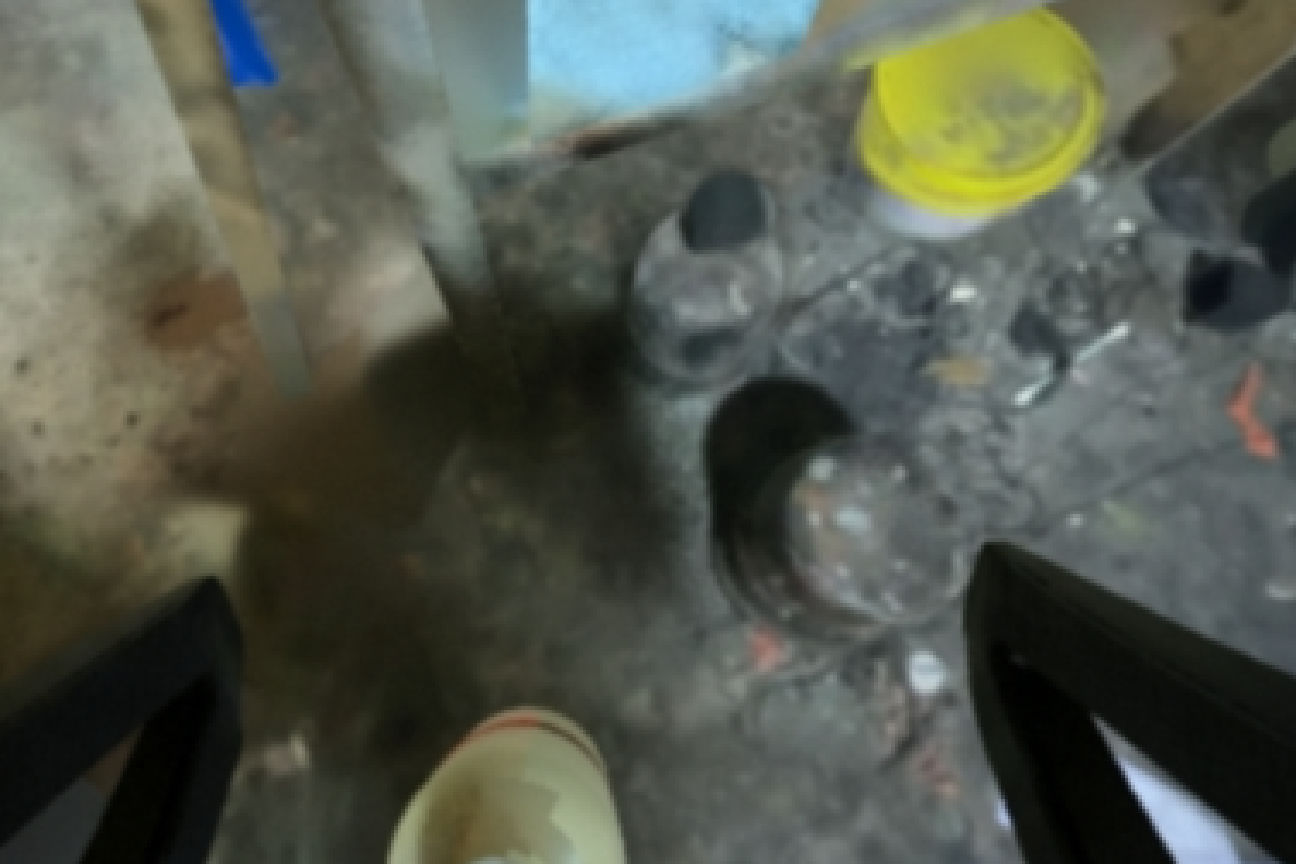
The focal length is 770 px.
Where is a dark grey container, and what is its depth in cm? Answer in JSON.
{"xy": [872, 519], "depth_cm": 28.6}
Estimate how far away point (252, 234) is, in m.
0.234
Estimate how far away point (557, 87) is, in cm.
15.6
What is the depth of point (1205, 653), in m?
0.067
